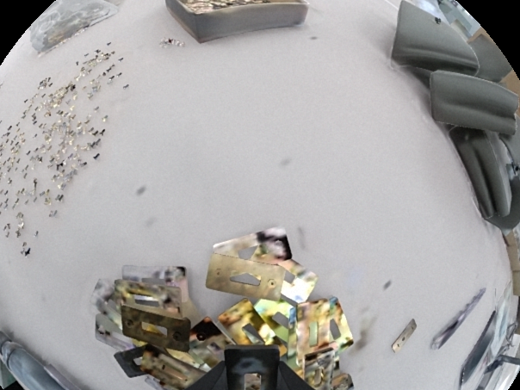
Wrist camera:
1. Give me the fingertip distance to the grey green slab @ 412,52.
0.374 m.
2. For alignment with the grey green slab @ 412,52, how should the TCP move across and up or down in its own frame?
Right by 0.212 m / up by 0.297 m.
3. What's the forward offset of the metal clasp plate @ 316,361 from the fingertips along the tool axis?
0.032 m.
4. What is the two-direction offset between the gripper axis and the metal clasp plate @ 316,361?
Right by 0.042 m / down by 0.023 m.
